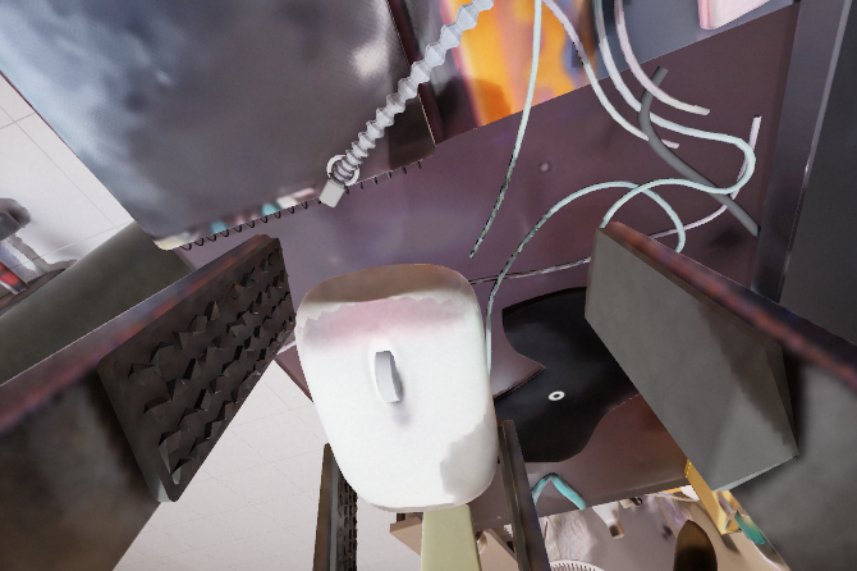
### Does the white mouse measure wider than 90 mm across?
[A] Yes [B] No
B

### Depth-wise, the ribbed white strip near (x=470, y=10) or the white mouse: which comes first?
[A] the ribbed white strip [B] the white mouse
B

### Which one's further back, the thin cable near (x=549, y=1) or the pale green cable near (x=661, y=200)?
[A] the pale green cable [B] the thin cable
A

